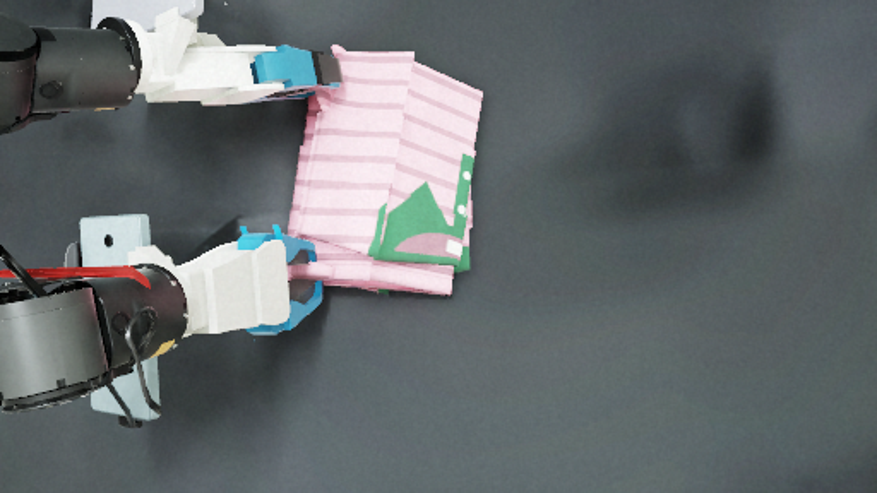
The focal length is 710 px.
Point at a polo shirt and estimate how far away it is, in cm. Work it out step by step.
Pixel: (411, 173)
Opposite edges: (374, 290), (395, 53)
Size in the image = √((395 - 374)² + (290 - 53)²) = 238 px
Actual size ≈ 23.4 cm
Distance = focal length · actual size / size in the image = 710 · 23.4 / 238 = 69.8 cm
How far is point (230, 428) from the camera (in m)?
0.65
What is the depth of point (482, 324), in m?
0.67
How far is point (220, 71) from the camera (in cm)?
56.7
